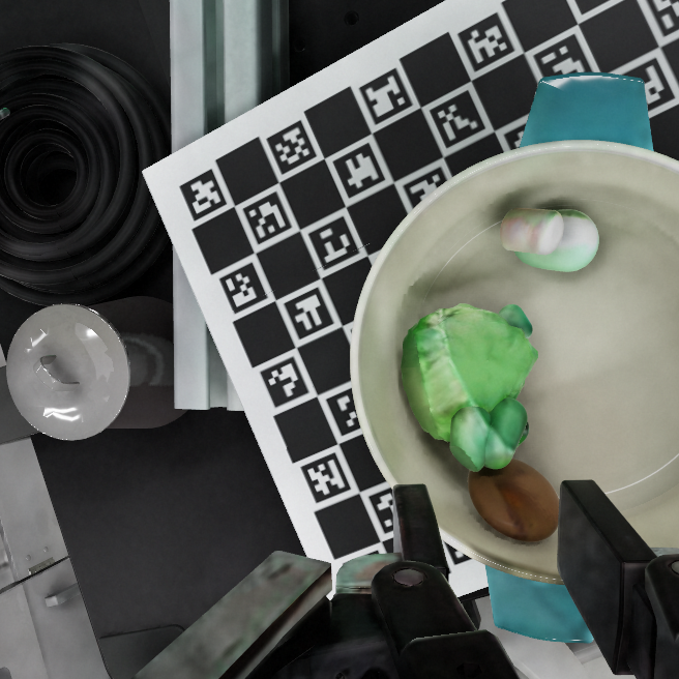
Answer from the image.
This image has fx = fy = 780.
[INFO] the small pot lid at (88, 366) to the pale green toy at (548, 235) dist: 0.18 meters
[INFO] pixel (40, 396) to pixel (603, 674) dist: 1.01 meters
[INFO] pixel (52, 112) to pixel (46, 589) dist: 0.73 meters
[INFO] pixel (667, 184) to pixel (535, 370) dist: 0.08 meters
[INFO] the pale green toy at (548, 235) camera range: 0.24 meters
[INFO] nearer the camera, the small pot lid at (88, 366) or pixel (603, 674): the small pot lid at (88, 366)
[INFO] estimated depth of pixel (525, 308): 0.28 meters
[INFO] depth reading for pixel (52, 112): 0.36 meters
